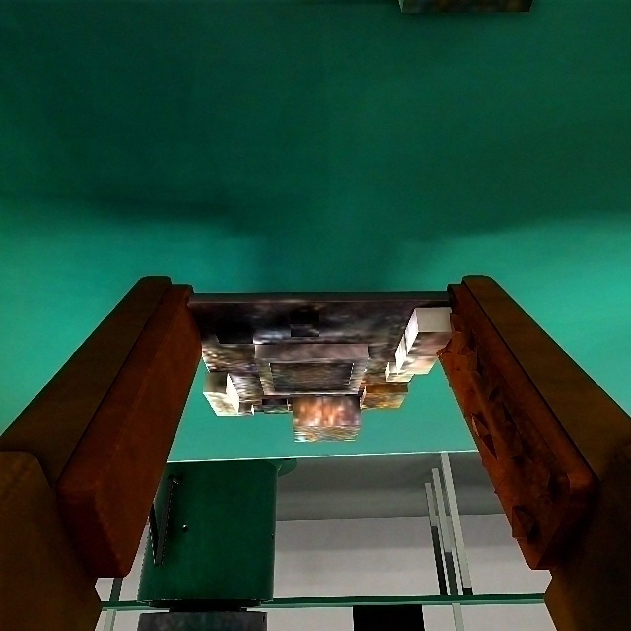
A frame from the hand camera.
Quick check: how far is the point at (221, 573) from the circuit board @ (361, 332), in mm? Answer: 306
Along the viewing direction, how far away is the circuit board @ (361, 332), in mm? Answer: 68
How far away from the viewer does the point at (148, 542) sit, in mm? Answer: 339
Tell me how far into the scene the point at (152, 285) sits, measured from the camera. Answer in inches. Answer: 2.4
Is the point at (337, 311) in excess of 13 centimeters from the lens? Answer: No.
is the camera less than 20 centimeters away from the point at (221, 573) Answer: No.
